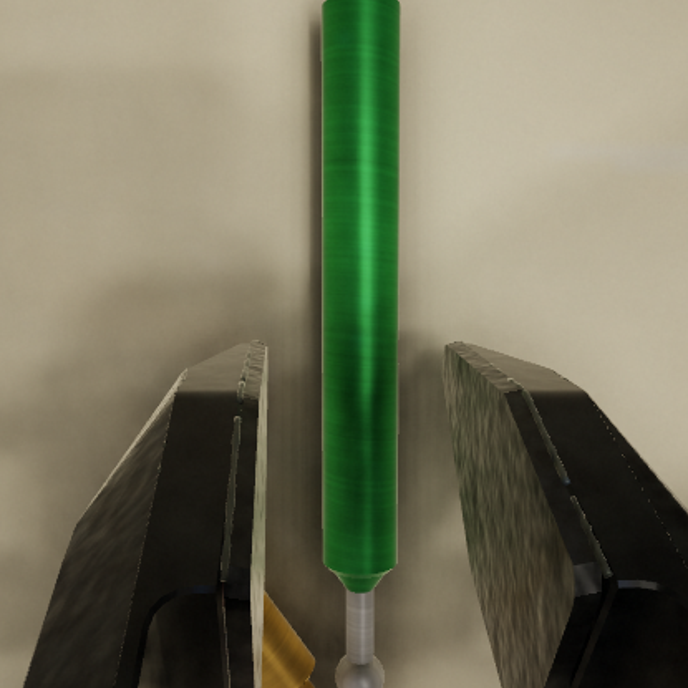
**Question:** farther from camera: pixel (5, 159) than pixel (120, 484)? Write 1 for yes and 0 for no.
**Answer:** 1

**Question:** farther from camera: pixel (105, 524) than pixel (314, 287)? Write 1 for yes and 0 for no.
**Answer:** 0

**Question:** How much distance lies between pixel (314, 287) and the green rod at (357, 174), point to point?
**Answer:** Approx. 21 mm.

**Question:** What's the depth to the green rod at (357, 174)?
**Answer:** Approx. 106 mm.

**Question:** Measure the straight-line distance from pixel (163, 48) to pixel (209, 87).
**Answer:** Approx. 9 mm.

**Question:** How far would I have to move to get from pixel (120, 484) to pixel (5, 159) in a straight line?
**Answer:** Approx. 71 mm.

